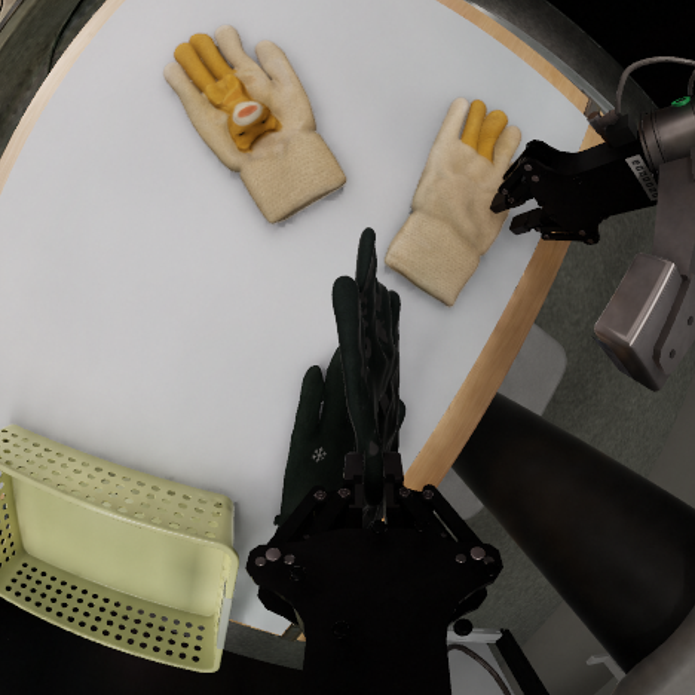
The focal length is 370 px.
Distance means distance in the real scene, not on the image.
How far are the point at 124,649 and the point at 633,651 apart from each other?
45.2cm

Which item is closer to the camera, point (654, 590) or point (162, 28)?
point (654, 590)

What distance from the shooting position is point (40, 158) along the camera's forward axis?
237 mm

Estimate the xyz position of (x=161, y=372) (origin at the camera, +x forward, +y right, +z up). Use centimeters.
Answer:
(29.2, -15.9, -2.0)

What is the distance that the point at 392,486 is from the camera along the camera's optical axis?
0.494 ft

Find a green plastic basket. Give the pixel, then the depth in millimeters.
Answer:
[103,547], 307 millimeters

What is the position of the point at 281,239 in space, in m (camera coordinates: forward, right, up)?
(0.290, -0.053, 0.087)

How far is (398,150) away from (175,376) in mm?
272

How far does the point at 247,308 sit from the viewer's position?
295 millimetres

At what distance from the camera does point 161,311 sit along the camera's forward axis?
284 millimetres

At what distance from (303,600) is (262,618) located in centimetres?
35.8

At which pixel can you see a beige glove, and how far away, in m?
(227, 107), 0.245 m

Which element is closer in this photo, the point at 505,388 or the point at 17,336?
the point at 17,336

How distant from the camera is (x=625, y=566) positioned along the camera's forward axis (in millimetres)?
174

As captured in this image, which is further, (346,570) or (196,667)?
(196,667)

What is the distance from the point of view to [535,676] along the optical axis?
0.96 meters

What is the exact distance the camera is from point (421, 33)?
0.890ft

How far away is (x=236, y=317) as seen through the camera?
0.29 m

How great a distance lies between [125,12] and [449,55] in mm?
331
